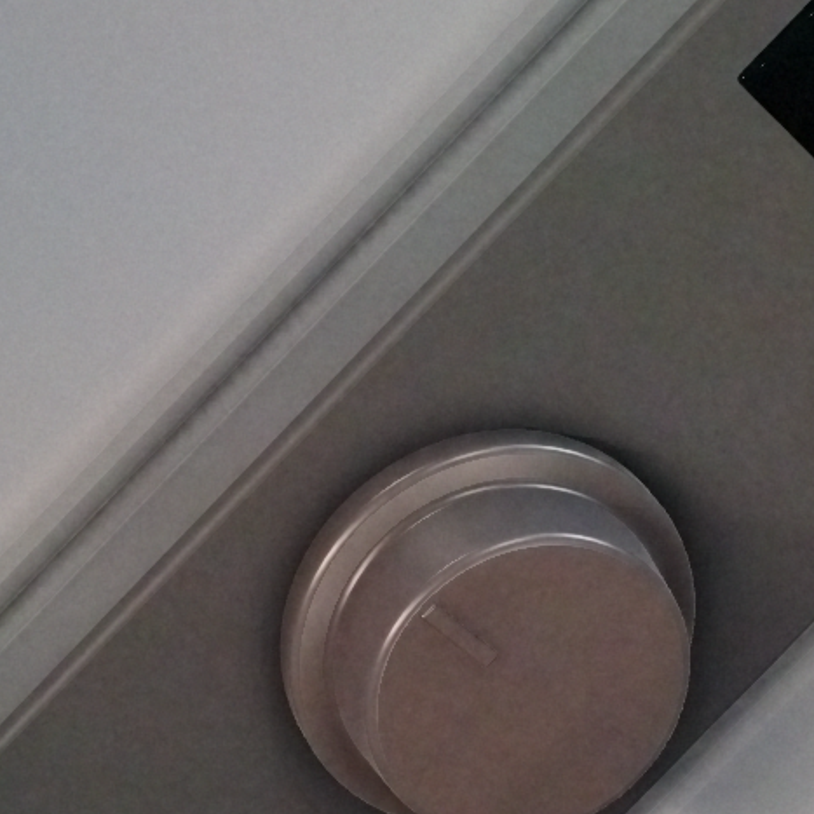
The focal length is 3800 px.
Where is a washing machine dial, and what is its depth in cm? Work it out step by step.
Location: (530, 556)
Endpoints: (284, 611), (689, 652)
Span in the image = sqrt((689 - 284)**2 + (652 - 611)**2) = 407 px
Actual span ~ 4.6 cm
Depth = focal length * actual span / span in the image = 3800 * 4.6 / 407 = 42.9 cm
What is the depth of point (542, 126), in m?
0.424
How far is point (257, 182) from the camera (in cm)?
42.5
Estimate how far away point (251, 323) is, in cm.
42.0
